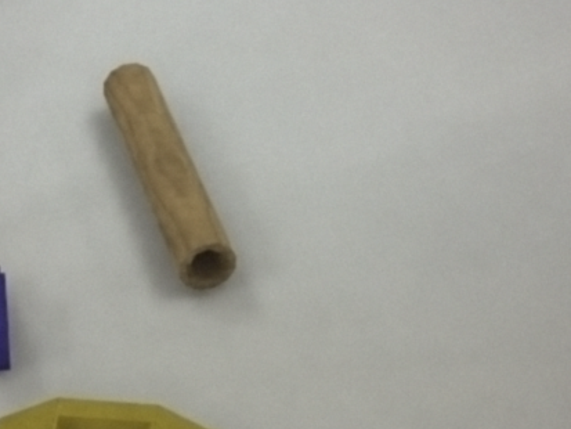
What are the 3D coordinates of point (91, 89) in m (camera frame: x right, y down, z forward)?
(-0.068, -0.044, 0.657)

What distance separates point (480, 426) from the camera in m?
0.534

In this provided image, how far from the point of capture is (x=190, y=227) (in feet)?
1.869

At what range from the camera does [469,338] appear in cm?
56.4

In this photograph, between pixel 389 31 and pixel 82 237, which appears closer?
pixel 82 237

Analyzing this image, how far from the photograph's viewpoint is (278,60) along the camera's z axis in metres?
0.678

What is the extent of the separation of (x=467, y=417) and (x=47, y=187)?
16.4 cm

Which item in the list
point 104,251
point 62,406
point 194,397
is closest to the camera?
point 62,406

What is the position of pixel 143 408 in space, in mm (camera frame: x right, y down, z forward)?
(-34, 46, 441)

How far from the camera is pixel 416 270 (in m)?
0.588

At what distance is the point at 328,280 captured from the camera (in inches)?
22.90

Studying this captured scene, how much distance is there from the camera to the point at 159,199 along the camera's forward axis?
58.6 centimetres

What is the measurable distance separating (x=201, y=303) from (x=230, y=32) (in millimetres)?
154

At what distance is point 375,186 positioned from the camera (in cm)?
62.1

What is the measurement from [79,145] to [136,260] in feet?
0.209

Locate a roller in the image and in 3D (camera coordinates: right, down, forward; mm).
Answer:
(141,101), at (-48, -37, 620)

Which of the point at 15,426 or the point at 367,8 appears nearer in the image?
the point at 15,426

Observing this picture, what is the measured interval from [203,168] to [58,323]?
0.090 m
